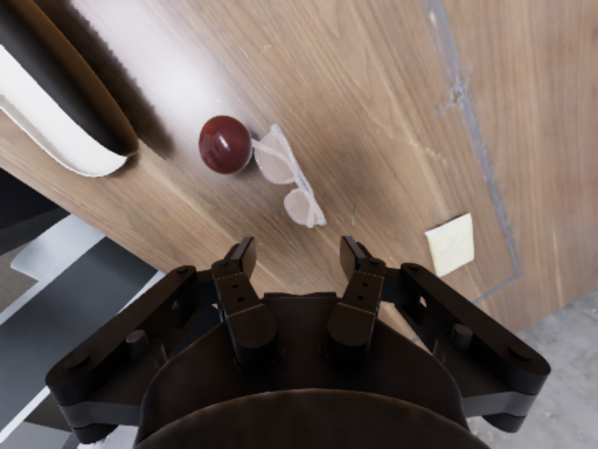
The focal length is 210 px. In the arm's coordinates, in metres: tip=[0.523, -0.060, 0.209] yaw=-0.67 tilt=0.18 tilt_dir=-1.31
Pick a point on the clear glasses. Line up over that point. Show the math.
Clear glasses: pixel (279, 166)
Where the gripper would land: (281, 194)
Error right in the image: about -0.002 m
Error up in the image: about 0.042 m
Image right, in the arm's axes = (cos(yaw), sin(yaw)) = (cos(-0.67), sin(-0.67)) = (0.784, -0.621)
Image up, in the arm's axes = (-sin(yaw), cos(yaw)) = (0.621, 0.784)
Move = error right * image right + error up * image up = -0.002 * (0.784, -0.621) + 0.042 * (0.621, 0.784) = (0.025, 0.034) m
Goal = tip + move = (0.523, -0.060) + (0.025, 0.034) = (0.548, -0.026) m
Distance to move = sqrt(0.025^2 + 0.034^2) = 0.042 m
Lined up already (within 0.02 m)? 0.042 >= 0.02, so no
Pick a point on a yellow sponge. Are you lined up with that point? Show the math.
Yellow sponge: pixel (460, 249)
Where the gripper would land: (281, 194)
Error right in the image: about 0.308 m
Error up in the image: about -0.110 m
Image right, in the arm's axes = (cos(yaw), sin(yaw)) = (cos(-0.67), sin(-0.67)) = (0.784, -0.621)
Image up, in the arm's axes = (-sin(yaw), cos(yaw)) = (0.621, 0.784)
Move = error right * image right + error up * image up = 0.308 * (0.784, -0.621) + (-0.110) * (0.621, 0.784) = (0.173, -0.278) m
Goal = tip + move = (0.523, -0.060) + (0.173, -0.278) = (0.696, -0.338) m
Distance to move = sqrt(0.173^2 + (-0.278)^2) = 0.327 m
Lined up (within 0.02 m)? 0.327 >= 0.02, so no
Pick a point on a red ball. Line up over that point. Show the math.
Red ball: pixel (220, 157)
Where the gripper would land: (281, 194)
Error right in the image: about -0.063 m
Error up in the image: about 0.056 m
Image right, in the arm's axes = (cos(yaw), sin(yaw)) = (cos(-0.67), sin(-0.67)) = (0.784, -0.621)
Image up, in the arm's axes = (-sin(yaw), cos(yaw)) = (0.621, 0.784)
Move = error right * image right + error up * image up = -0.063 * (0.784, -0.621) + 0.056 * (0.621, 0.784) = (-0.015, 0.083) m
Goal = tip + move = (0.523, -0.060) + (-0.015, 0.083) = (0.508, 0.023) m
Distance to move = sqrt((-0.015)^2 + 0.083^2) = 0.084 m
Lined up already (within 0.02 m)? 0.084 >= 0.02, so no
